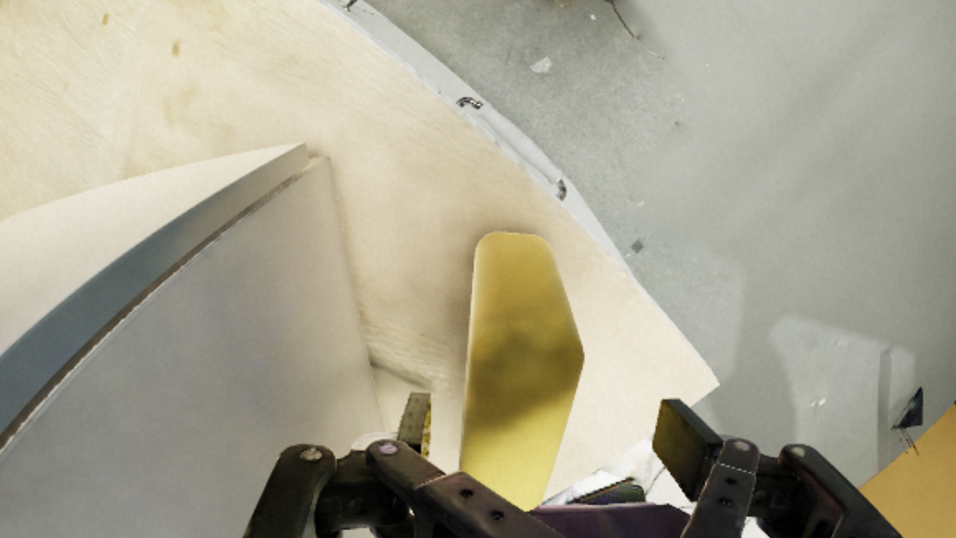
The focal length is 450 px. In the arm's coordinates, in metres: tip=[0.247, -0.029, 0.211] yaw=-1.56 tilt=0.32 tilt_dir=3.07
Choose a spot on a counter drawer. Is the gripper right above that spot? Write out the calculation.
Counter drawer: at (548, 170)
Where the gripper would land: (513, 220)
Offset right in the image ≈ 0.036 m
Offset up in the image ≈ 0.024 m
Image right, in the arm's axes = (cos(yaw), sin(yaw)) = (cos(-1.56), sin(-1.56)) = (0.011, -1.000)
Image up, in the arm's axes = (-sin(yaw), cos(yaw)) = (1.000, 0.011)
Move = offset right · image right + offset up · image up = 0.036 · (0.011, -1.000) + 0.024 · (1.000, 0.011) = (0.024, -0.036) m
Goal = tip + move = (0.247, -0.029) + (0.024, -0.036) = (0.271, -0.065) m
Length of the move = √(0.024² + (-0.036)²) = 0.043 m
Lined up (within 0.02 m)? 0.043 ≥ 0.02, so no
